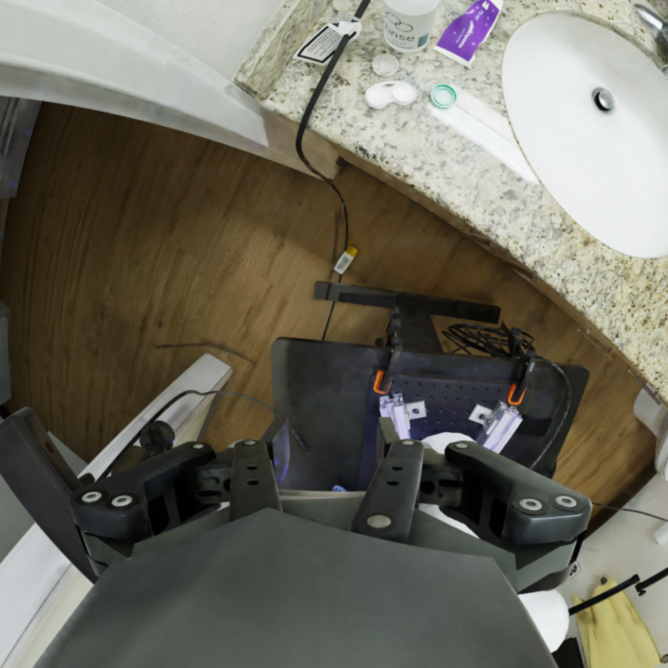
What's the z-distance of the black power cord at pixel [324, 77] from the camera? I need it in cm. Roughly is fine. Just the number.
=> 32
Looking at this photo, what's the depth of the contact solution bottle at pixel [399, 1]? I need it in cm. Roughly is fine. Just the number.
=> 22
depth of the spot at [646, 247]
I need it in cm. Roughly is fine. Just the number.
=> 40
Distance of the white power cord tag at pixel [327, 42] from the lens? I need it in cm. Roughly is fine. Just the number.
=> 29
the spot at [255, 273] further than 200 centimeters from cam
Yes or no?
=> no
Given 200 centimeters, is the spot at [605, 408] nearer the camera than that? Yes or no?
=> yes
